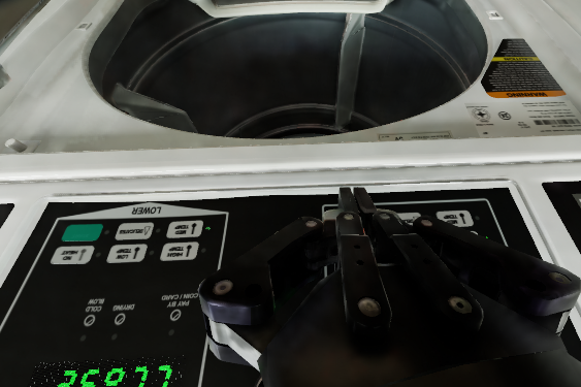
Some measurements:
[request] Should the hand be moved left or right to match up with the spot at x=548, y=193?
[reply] Going by the photo, right.
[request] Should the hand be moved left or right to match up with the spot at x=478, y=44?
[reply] Going by the photo, right.
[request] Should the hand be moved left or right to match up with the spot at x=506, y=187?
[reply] Going by the photo, right.
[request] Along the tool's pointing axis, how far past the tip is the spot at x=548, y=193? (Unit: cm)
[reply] Close to 1.3 centimeters.
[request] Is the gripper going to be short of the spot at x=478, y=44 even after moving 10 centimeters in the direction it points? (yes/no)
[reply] yes
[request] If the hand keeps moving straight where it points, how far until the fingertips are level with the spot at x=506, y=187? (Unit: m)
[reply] About 0.019 meters.
